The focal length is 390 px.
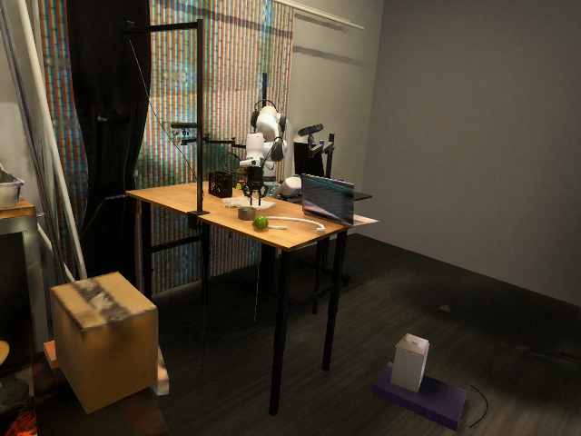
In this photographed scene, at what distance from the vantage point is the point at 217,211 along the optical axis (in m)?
1.981

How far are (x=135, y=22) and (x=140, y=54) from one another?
164 mm

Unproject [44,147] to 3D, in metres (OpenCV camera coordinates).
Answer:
(-1.350, -0.385, 2.155)

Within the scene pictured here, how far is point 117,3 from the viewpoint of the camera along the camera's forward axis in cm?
211.9

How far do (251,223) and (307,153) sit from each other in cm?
147.3

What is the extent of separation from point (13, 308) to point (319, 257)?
5.627 feet

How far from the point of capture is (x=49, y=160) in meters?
2.163

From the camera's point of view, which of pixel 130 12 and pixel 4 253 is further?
pixel 130 12

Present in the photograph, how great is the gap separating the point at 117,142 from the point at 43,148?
0.382 m

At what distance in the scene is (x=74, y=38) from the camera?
6.638 ft

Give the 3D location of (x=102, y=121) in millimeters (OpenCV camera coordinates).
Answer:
(-1054, -541, 2202)

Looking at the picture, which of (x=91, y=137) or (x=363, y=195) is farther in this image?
(x=363, y=195)

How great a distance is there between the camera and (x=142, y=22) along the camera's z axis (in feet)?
7.297

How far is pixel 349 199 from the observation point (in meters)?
1.807

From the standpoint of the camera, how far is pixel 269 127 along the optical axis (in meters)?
2.080

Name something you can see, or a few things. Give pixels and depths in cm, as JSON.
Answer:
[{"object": "laptop", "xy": [332, 204], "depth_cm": 188.4}, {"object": "black honeycomb box", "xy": [223, 185], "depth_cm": 223.5}]

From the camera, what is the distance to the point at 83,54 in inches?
81.17

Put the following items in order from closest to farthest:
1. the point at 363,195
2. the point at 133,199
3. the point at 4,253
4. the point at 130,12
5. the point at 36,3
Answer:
1. the point at 4,253
2. the point at 36,3
3. the point at 130,12
4. the point at 133,199
5. the point at 363,195
